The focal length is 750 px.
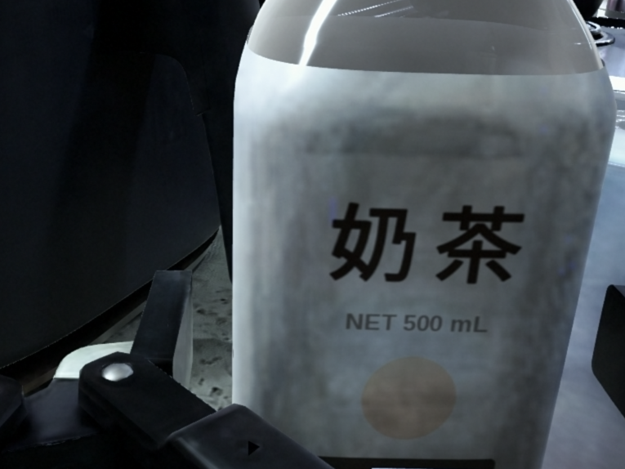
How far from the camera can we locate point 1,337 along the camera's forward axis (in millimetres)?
278

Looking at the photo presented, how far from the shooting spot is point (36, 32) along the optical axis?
0.257m

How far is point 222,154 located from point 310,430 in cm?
18.1

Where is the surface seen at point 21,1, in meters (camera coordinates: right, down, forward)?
(-0.098, -0.079, 0.249)

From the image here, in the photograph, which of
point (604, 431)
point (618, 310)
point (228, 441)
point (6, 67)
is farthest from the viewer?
point (6, 67)

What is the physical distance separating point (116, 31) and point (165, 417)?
0.222 m

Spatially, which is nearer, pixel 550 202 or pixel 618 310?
pixel 550 202

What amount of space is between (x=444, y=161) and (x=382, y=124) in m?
0.010

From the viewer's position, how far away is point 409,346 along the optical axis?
11.7 centimetres

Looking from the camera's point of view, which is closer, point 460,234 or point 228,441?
point 228,441

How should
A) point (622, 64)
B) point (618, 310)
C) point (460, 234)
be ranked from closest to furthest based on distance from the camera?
point (460, 234), point (618, 310), point (622, 64)

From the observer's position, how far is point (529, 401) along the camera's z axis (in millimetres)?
124

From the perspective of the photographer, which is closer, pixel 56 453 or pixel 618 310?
pixel 56 453

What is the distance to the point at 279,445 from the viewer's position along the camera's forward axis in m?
0.089

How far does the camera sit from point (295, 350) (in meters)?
0.118

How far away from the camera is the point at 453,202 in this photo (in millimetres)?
107

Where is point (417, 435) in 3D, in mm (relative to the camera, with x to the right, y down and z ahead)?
(17, 33, 124)

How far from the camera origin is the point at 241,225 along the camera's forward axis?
115 millimetres

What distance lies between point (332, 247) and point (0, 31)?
18.6cm

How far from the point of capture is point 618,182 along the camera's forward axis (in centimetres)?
18.4

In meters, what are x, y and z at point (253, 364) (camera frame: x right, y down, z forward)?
(-0.010, 0.021, 0.122)

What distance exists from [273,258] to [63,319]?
0.214 m

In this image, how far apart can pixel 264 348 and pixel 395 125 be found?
42 millimetres
